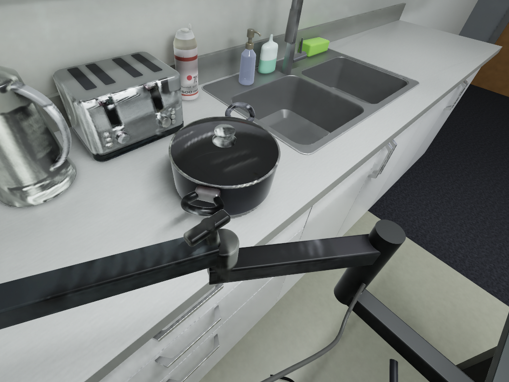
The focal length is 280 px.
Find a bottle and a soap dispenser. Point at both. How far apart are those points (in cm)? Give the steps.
Bottle: pixel (187, 59), depth: about 88.1 cm
Soap dispenser: pixel (247, 75), depth: about 105.6 cm
Offset across the image: about 19.7 cm
Depth offset = 105.6 - 88.1 = 17.5 cm
Straight-line distance = sqrt(offset across the image^2 + depth offset^2) = sqrt(19.7^2 + 17.5^2) = 26.4 cm
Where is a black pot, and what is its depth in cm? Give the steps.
Position in the image: (258, 192)
Edges: (176, 188), (268, 193)
Apparent size = sqrt((268 - 176)^2 + (193 - 188)^2) = 92 px
Physical size: about 20.3 cm
Distance from the camera = focal length * physical size / apparent size = 280 * 20.3 / 92 = 61.8 cm
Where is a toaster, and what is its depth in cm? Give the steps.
Position in the image: (110, 116)
Edges: (69, 120), (180, 77)
Apparent size = sqrt((180 - 69)^2 + (120 - 77)^2) = 119 px
Physical size: about 30.8 cm
Distance from the camera = focal length * physical size / apparent size = 280 * 30.8 / 119 = 72.5 cm
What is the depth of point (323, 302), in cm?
139.0
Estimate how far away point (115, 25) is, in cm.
78.3
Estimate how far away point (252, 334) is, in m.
1.268
